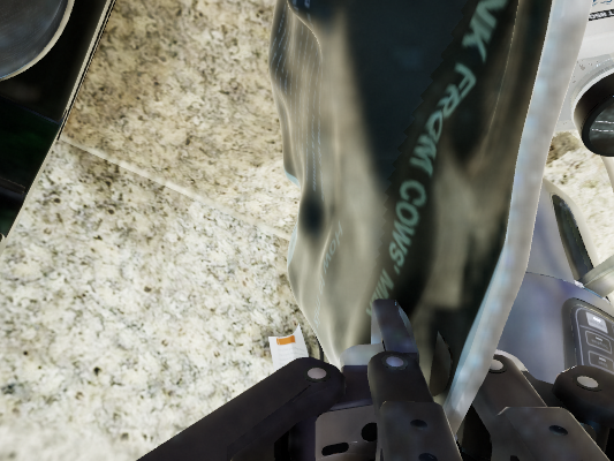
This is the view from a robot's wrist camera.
The camera sees the spot at (x=82, y=111) at a depth of 0.535 meters.
Between the spot at (x=513, y=133) and the spot at (x=189, y=156), the one lying at greater depth is the spot at (x=189, y=156).
Measured point to point, the spot at (x=189, y=156) and the spot at (x=19, y=387) are 0.284 meters apart.
The image puts the spot at (x=335, y=324) at a depth of 0.228 meters.
Out of the spot at (x=263, y=155) and the spot at (x=19, y=387), closest to the camera is the spot at (x=19, y=387).
